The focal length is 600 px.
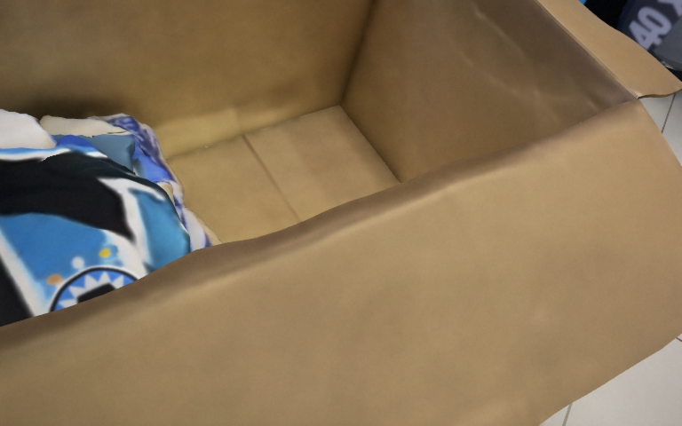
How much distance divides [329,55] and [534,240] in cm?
43.2

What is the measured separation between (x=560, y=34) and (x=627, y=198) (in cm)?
16.5

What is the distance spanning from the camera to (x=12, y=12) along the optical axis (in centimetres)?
50.3

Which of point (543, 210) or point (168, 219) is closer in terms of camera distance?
point (543, 210)

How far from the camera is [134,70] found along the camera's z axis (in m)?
0.60

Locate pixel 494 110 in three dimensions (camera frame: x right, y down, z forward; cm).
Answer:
(15.2, -10.2, 59.2)

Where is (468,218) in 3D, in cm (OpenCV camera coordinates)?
(7.6, 0.3, 35.6)

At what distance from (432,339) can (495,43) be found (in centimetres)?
34.5

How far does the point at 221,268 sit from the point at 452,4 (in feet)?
1.39

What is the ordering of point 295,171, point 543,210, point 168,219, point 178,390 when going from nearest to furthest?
point 178,390, point 543,210, point 168,219, point 295,171

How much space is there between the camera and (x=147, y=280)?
27.1cm

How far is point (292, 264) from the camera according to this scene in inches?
11.89

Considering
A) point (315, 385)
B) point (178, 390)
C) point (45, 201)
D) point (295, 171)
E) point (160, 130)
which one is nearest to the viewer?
point (178, 390)

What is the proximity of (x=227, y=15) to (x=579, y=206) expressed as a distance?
39.9 cm

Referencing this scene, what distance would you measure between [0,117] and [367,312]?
371 millimetres

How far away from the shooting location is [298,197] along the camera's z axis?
70.5cm

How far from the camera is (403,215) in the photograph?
338 mm

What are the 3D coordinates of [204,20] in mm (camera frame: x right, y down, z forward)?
(-137, -194, 602)

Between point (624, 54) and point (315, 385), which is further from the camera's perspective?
point (624, 54)

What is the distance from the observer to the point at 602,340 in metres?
0.38

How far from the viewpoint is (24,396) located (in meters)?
0.24

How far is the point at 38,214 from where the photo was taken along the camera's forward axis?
41.8 centimetres

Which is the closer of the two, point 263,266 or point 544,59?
point 263,266
